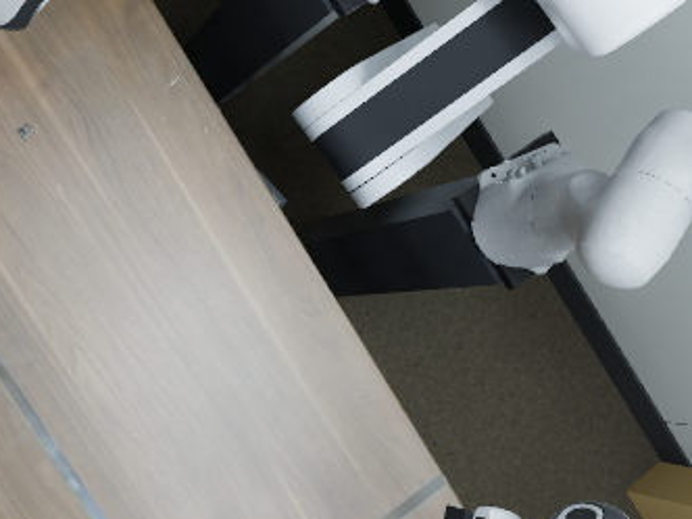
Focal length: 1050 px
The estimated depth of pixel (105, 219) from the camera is 1.47 meters.
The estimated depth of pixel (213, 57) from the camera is 2.11 meters.
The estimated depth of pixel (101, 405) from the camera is 1.45 meters.
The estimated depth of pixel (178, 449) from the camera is 1.49 meters.
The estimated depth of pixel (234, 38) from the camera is 1.97 meters.
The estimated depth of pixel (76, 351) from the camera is 1.44 meters.
